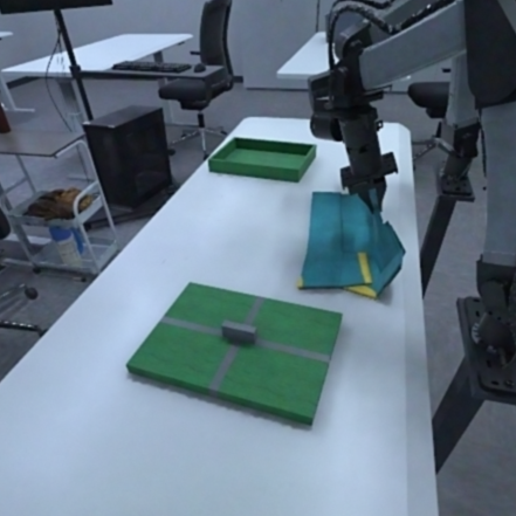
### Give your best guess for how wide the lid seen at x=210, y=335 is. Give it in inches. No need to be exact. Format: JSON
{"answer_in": 12}

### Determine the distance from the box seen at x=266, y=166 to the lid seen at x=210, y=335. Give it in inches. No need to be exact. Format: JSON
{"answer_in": 26}

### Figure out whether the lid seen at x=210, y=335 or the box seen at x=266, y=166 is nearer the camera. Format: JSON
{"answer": "lid"}

